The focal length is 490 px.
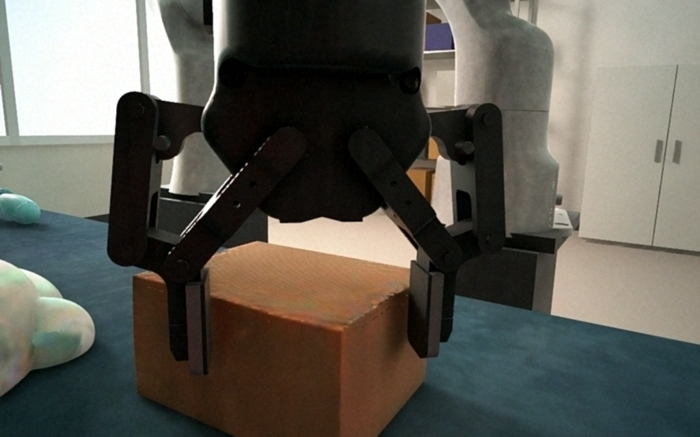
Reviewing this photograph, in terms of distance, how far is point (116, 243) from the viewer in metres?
0.168

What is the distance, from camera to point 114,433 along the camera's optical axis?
8.28 inches

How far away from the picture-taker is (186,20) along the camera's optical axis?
0.808m

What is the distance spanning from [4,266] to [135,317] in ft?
0.373

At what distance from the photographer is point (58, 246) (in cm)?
51.1

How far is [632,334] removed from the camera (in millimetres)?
323

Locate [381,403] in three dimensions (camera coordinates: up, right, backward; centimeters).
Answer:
(-7.9, 1.3, -20.9)

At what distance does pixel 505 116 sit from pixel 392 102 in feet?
1.318

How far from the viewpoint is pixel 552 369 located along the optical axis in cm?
27.3

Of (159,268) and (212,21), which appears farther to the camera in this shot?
(212,21)

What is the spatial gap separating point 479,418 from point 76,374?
205 mm

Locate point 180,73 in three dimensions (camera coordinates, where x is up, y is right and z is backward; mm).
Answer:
(235, -275, -796)

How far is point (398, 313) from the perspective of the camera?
0.214 meters

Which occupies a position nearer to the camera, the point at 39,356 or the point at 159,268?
the point at 159,268

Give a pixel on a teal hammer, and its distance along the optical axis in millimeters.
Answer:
[22, 212], 599 millimeters

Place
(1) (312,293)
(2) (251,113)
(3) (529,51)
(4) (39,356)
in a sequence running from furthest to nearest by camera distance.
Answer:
(3) (529,51) → (4) (39,356) → (1) (312,293) → (2) (251,113)

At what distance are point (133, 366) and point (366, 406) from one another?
0.470 ft

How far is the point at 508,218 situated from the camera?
1.809 feet
